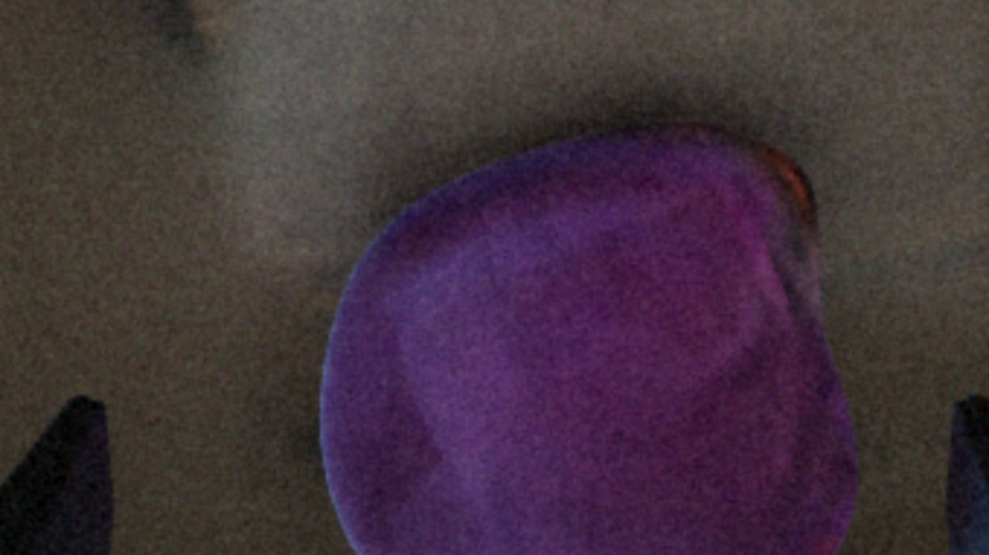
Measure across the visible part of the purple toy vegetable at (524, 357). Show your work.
Physical size ≈ 4.6 cm
Endpoints: (326, 357), (831, 357)
Size in pixels = 831 − 326 = 505 px
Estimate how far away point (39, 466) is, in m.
0.16
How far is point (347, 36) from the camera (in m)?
0.19
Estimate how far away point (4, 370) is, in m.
0.21
